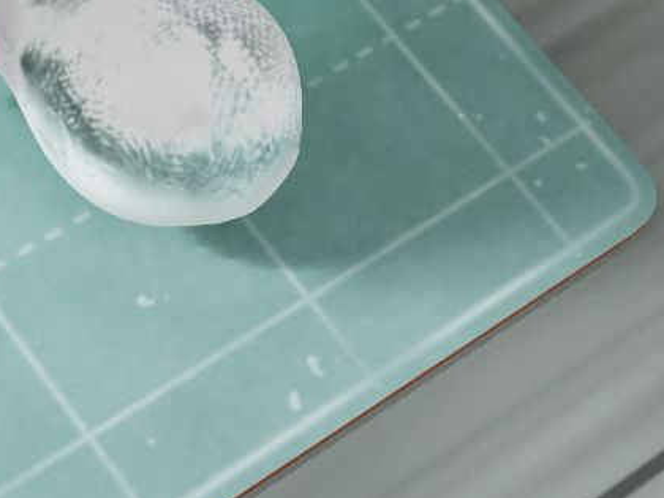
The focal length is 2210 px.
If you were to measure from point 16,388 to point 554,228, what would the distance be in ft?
0.356

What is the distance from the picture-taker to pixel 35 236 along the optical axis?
1.350 ft

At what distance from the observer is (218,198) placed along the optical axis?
377 mm

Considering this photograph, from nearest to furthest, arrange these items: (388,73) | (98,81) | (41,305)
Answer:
1. (98,81)
2. (41,305)
3. (388,73)

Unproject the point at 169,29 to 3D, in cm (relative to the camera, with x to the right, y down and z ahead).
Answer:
(-2.7, -3.7, 36.9)

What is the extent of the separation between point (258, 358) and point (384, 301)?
0.089ft

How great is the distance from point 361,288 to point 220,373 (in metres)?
0.032

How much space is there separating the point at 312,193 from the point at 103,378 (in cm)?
5.6

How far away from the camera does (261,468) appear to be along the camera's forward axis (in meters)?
0.397

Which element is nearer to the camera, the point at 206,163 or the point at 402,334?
the point at 206,163

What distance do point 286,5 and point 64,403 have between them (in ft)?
0.320

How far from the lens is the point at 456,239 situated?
42.4 centimetres

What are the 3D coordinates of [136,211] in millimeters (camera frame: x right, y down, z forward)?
(-34, -7, 380)

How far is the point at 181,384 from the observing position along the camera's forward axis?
1.318 feet

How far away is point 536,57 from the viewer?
44.5 cm

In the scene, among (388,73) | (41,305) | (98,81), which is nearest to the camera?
(98,81)

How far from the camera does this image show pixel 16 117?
1.386 ft

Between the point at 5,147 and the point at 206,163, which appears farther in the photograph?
the point at 5,147

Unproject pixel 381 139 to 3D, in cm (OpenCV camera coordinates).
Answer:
(1.0, -2.1, 43.2)

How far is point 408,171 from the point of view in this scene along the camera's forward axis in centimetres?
42.9

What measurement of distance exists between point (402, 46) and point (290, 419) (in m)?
0.085

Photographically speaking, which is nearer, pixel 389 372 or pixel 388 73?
pixel 389 372

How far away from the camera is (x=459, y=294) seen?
0.418 m
